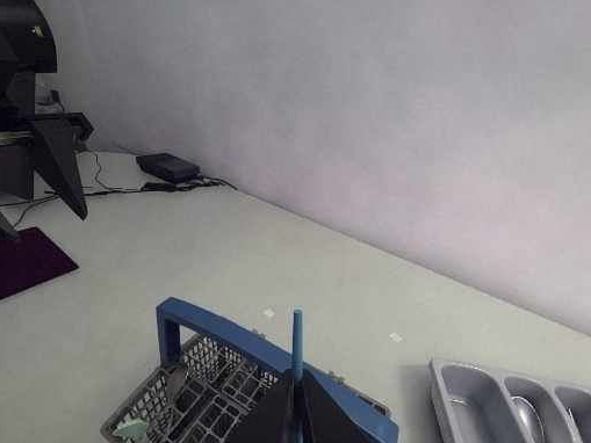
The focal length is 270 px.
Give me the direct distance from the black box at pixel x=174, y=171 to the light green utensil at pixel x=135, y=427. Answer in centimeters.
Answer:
Roughly 88.3 cm
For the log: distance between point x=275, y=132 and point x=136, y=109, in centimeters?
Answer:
Roughly 90.3 cm
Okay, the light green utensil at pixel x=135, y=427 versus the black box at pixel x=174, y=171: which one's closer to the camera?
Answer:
The light green utensil
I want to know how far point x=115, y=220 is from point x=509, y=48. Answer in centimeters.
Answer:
Roughly 96.0 cm
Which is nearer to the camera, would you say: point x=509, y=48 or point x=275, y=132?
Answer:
Point x=509, y=48
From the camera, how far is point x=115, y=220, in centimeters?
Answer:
Roughly 74.5 cm
